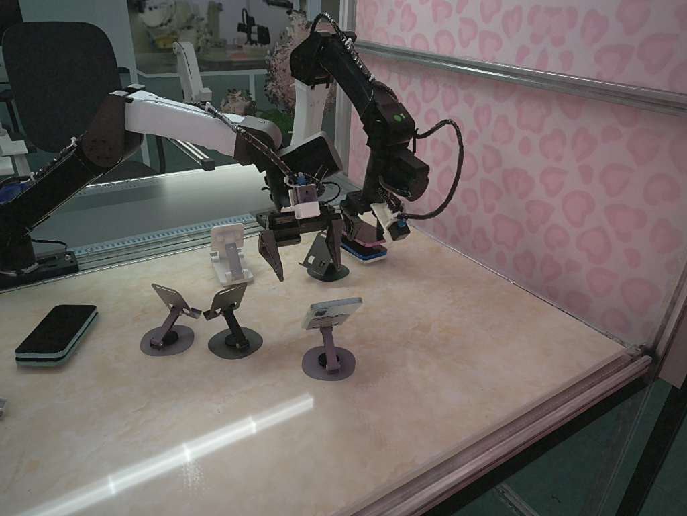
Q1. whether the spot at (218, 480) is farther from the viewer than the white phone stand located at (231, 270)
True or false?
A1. False

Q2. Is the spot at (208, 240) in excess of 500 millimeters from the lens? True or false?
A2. True

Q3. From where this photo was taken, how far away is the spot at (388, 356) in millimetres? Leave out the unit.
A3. 814

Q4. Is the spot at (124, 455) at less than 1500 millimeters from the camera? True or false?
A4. True

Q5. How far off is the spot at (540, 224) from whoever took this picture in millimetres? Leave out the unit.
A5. 1062

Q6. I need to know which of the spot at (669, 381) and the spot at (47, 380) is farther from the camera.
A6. spot at (669, 381)

